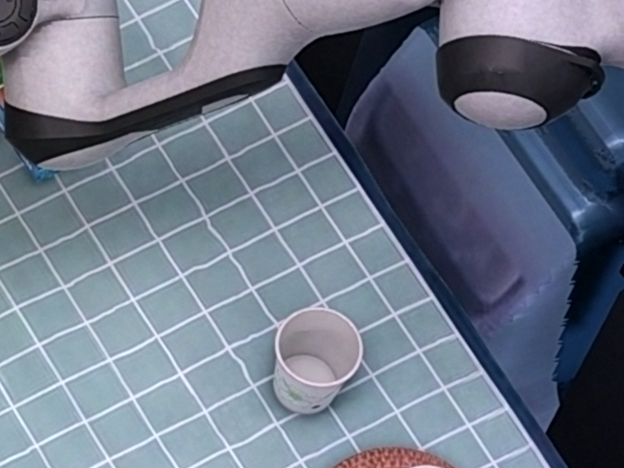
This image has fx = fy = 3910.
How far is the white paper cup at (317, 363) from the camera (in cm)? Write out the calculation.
Real span ~ 6.9 cm
Edges: (277, 330), (342, 384)
Span in the image = sqrt((342 - 277)**2 + (384 - 330)**2) = 85 px
Depth = focal length * real span / span in the image = 3910 * 6.9 / 85 = 317.4 cm
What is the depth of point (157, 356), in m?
3.27
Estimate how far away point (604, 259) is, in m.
3.48
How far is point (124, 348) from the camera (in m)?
3.27
